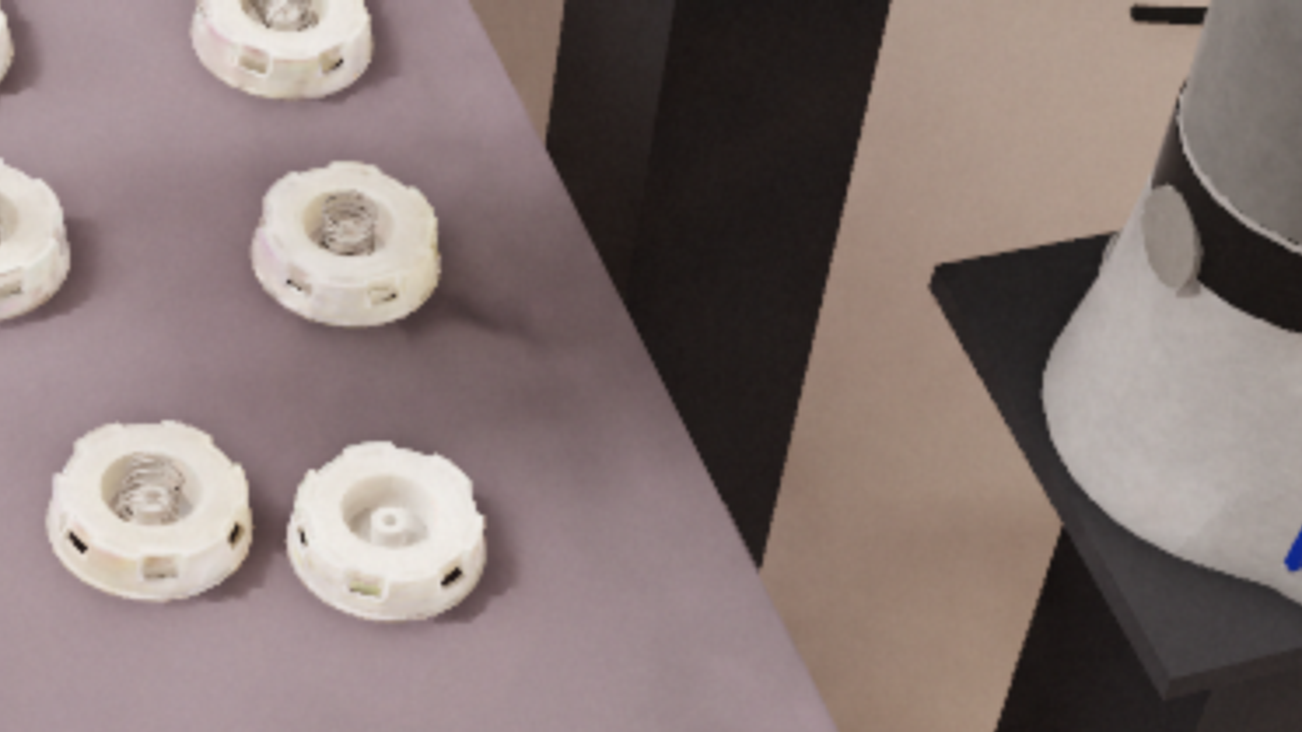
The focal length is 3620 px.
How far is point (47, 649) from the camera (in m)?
1.162
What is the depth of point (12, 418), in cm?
121.4
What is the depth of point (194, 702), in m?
1.163
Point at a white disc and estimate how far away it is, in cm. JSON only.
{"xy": [411, 520], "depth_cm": 121.9}
